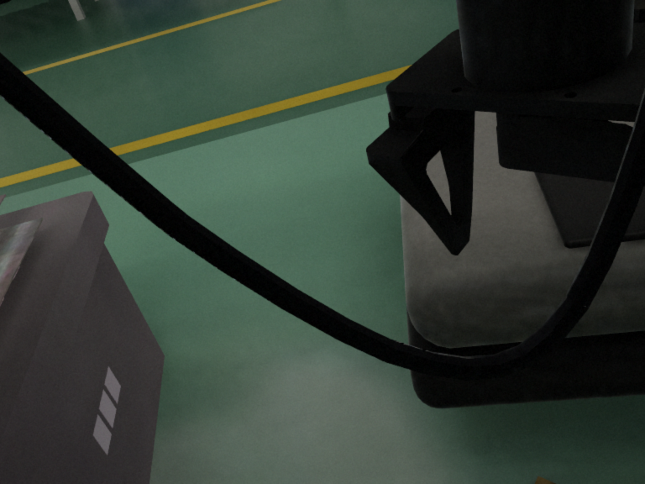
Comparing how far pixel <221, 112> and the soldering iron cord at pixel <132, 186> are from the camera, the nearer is the soldering iron cord at pixel <132, 186>.
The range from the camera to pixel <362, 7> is 77.9 in.
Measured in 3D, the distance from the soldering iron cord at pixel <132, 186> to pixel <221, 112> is 58.5 in.
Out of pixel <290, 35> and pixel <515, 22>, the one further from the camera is pixel <290, 35>.
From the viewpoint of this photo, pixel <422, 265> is 21.4 in away.
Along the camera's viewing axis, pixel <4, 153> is 65.6 in out.
